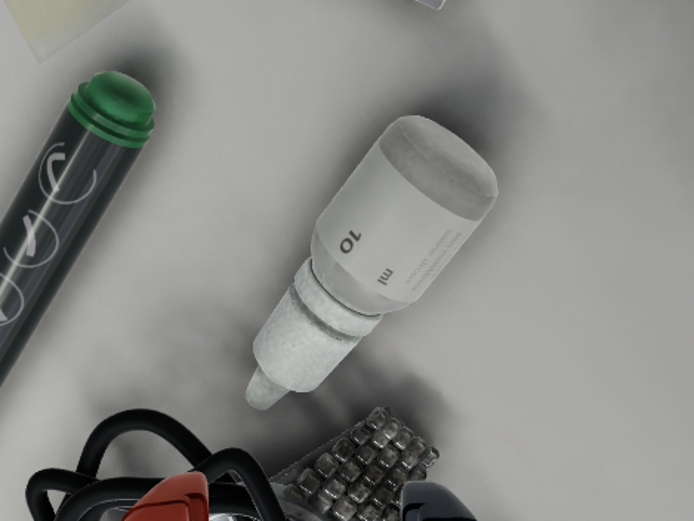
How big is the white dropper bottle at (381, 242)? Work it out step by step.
Real size ≈ 3.6 cm
Edge pixels: (338, 300), (460, 139)
Apparent size = √((460 - 338)² + (300 - 139)²) = 202 px
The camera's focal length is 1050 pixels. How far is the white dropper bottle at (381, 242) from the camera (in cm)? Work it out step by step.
Distance from the camera = focal length × real size / apparent size = 1050 × 3.6 / 202 = 18.7 cm
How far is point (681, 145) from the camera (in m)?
0.195
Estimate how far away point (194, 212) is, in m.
0.205
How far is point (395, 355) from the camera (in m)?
0.212
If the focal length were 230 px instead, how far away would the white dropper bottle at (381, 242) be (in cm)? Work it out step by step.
Distance from the camera = focal length × real size / apparent size = 230 × 3.6 / 202 = 4.1 cm
